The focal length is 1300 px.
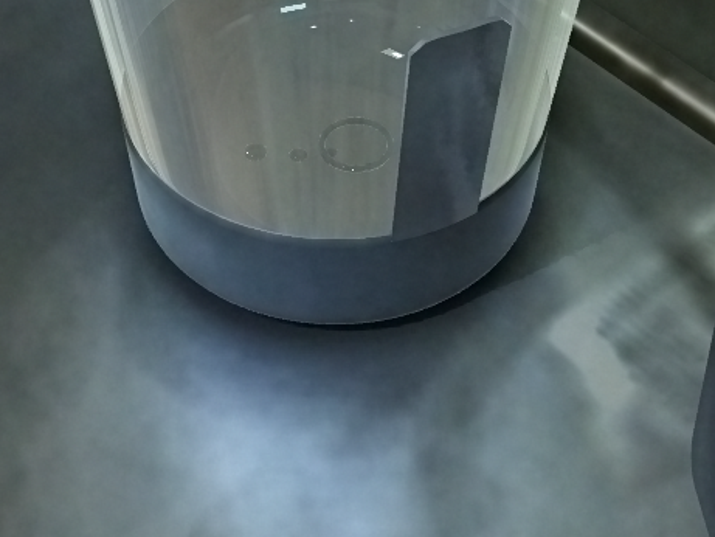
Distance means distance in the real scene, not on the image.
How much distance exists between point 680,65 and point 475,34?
9.5cm

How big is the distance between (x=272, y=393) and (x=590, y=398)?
2.07 inches

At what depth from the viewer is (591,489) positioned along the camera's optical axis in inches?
8.01

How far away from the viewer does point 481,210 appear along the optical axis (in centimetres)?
20.9

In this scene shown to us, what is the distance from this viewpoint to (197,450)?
0.207 metres

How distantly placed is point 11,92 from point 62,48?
0.016m

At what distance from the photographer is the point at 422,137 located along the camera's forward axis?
0.604 feet

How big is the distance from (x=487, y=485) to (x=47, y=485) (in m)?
0.069

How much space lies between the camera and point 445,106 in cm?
18.1

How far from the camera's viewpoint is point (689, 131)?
9.82 inches

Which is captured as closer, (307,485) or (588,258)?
(307,485)

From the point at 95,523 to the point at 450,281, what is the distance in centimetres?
7.0

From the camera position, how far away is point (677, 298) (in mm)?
225

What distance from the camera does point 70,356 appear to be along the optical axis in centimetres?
21.9

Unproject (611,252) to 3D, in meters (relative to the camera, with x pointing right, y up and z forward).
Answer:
(0.046, 0.003, 0.233)

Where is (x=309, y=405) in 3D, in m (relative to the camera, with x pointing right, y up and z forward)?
(-0.008, -0.023, 0.213)

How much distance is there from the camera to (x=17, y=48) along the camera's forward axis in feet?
0.883

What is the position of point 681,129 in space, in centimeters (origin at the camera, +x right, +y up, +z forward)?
(6.2, 2.7, 25.0)

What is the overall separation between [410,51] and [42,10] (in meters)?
0.133
